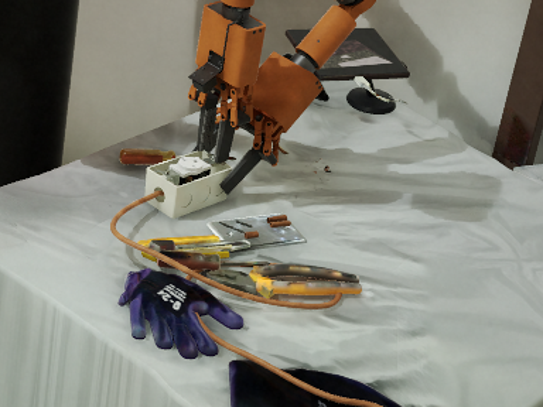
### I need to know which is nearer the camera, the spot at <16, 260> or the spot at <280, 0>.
spot at <16, 260>

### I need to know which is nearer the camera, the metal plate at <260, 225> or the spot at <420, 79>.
metal plate at <260, 225>

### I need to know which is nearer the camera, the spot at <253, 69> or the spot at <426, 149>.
spot at <253, 69>

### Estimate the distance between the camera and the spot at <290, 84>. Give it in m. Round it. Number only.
2.2

